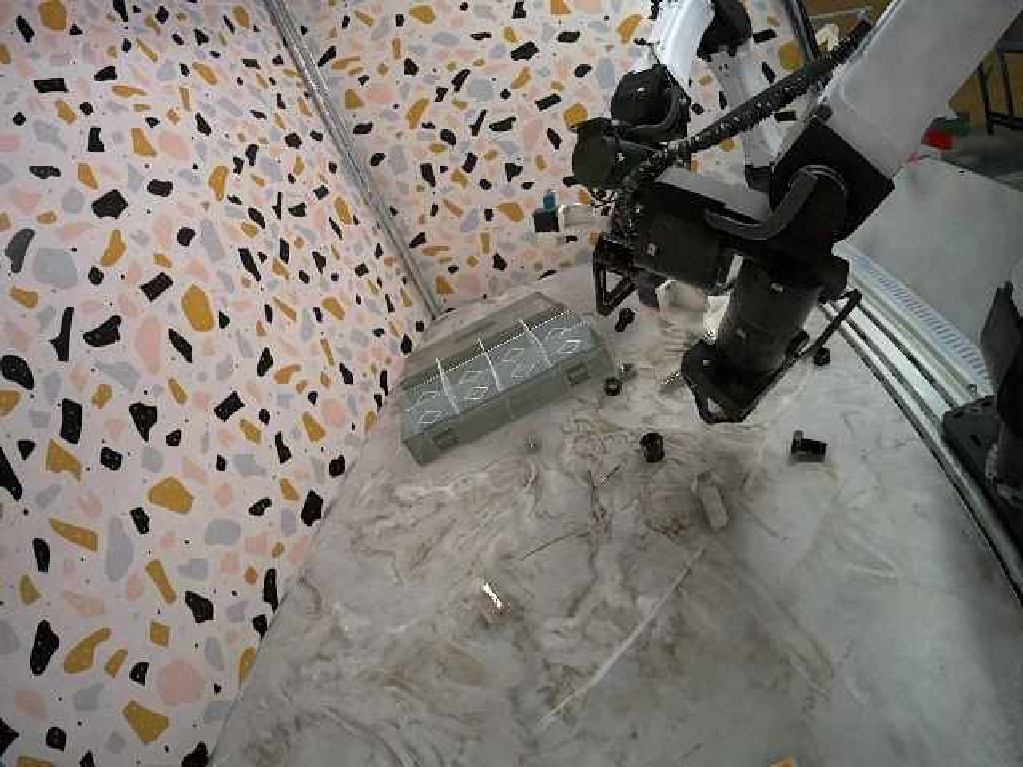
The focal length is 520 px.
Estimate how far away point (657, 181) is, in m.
0.299
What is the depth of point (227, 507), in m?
0.565
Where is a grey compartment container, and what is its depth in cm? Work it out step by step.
Pixel: (438, 387)
Endpoints: (398, 420), (596, 321)
Span in pixels = √((596 - 398)² + (420 - 321)²) = 221 px
Real span ≈ 31.0 cm
Distance = focal length × real span / span in pixels = 520 × 31.0 / 221 = 72.9 cm
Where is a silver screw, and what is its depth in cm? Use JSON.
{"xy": [713, 507], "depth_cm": 41.2}
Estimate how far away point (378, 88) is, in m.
1.023
